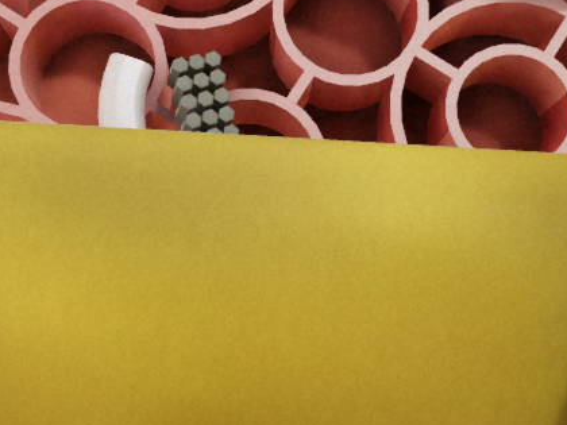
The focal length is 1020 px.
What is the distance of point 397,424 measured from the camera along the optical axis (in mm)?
85

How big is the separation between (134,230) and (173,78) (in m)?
0.101

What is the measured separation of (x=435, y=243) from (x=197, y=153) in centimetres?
2.2

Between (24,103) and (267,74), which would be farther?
(267,74)

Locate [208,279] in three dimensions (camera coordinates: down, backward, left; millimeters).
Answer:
(6, -85, 6)

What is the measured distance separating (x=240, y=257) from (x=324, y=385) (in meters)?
0.013

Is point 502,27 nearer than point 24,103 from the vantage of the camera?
No

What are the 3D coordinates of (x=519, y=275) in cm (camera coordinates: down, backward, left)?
(0.5, -8.6, -2.0)

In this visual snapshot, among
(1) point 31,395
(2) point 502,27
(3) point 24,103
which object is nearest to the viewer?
(1) point 31,395

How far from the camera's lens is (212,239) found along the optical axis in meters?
0.086

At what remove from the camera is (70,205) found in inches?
3.37

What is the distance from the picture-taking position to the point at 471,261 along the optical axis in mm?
86

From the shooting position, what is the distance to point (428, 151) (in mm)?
88

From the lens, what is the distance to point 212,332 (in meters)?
0.085

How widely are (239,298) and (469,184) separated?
0.071 ft

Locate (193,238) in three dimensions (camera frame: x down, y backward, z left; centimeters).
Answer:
(0.2, -8.6, 0.8)

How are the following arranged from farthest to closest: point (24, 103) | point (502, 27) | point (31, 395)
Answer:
point (502, 27) > point (24, 103) > point (31, 395)

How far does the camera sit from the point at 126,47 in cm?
21.0

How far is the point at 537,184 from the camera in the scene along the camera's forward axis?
0.287 ft

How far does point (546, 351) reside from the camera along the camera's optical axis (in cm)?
8.6

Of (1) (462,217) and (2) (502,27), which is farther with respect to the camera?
(2) (502,27)

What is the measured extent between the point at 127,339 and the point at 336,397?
0.059 ft
